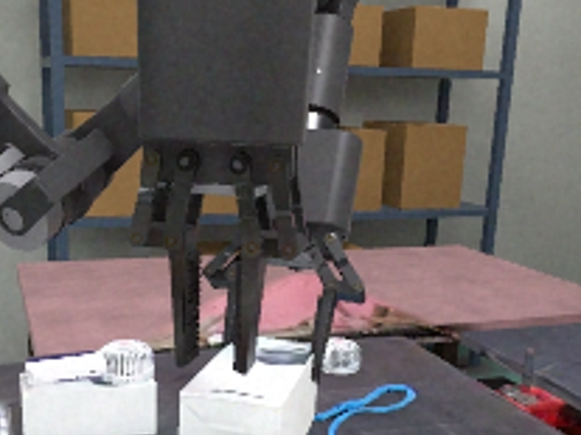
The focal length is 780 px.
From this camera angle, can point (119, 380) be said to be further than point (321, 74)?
Yes

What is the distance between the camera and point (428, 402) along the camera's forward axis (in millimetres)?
983

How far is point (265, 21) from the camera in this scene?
38.4cm

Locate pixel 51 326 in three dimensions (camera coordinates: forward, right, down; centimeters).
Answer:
(150.4, -47.4, 21.6)

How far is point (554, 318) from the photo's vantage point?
176.5cm

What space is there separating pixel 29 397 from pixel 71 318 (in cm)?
79.9

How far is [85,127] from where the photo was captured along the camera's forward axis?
813 millimetres

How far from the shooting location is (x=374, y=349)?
1.184 metres

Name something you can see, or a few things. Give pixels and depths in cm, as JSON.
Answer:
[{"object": "handheld fan", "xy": [138, 357], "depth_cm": 83.2}, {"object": "white fan box", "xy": [133, 411], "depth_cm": 83.0}]

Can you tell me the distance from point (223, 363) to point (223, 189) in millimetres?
177

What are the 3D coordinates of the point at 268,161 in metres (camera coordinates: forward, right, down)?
(0.399, -0.012, -0.028)

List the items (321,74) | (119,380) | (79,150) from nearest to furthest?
(321,74) → (79,150) → (119,380)

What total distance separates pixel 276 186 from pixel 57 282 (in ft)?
5.163

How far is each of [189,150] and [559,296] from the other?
1695 mm

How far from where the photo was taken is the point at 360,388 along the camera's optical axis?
1019mm

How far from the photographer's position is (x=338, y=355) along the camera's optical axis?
108.0 cm

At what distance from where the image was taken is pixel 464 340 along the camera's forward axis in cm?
128.7
